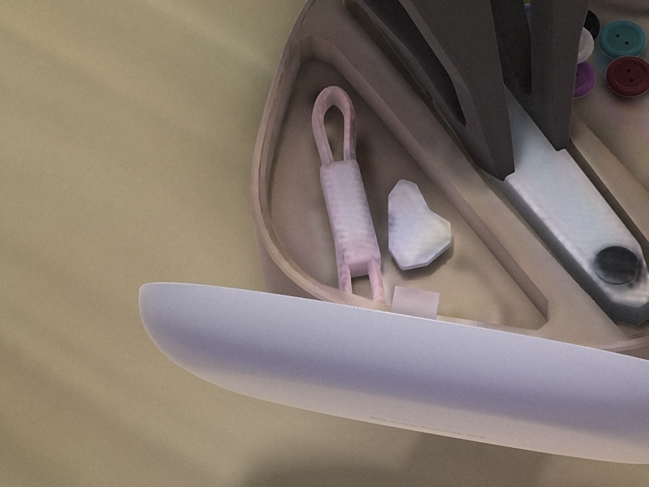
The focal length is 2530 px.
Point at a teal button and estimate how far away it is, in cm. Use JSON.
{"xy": [629, 33], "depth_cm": 60.6}
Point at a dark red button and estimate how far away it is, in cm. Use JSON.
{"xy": [627, 71], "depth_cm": 60.1}
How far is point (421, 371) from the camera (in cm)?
44.5
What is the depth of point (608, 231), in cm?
56.6
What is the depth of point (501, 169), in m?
0.574
